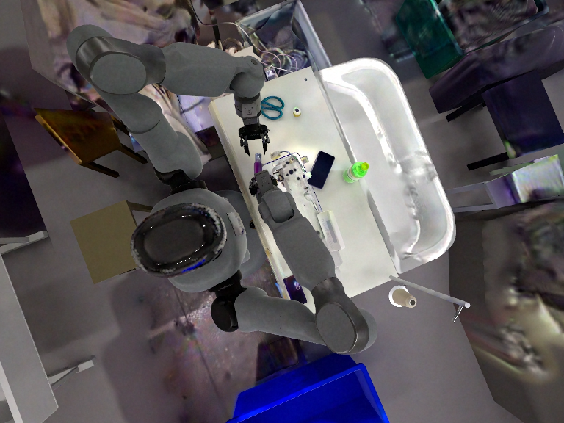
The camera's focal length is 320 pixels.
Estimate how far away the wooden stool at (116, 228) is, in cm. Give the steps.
Actual span ≈ 35.7 cm
Opposite edges: (108, 206), (132, 270)
Span in pixels = √((132 − 108)² + (270 − 206)²) = 68 px
Distance from the camera = focal length × actual span / span in pixels = 320 × 35.7 / 68 = 168.0 cm
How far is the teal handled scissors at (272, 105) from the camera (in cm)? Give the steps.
Actual span ≈ 10.9 cm
Opposite edges: (272, 96), (272, 119)
Span in pixels = 119 − 96 = 23 px
Distance from the camera = focal length × actual span / span in pixels = 320 × 10.9 / 23 = 151.7 cm
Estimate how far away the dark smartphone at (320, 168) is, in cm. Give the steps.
Actual span ≈ 16.8 cm
Opposite edges: (313, 187), (327, 153)
Span in pixels = √((327 − 313)² + (187 − 153)²) = 37 px
Distance from the camera = focal length × actual span / span in pixels = 320 × 16.8 / 37 = 145.3 cm
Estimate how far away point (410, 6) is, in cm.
211.0
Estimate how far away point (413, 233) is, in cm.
167.0
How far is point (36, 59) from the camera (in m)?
1.56
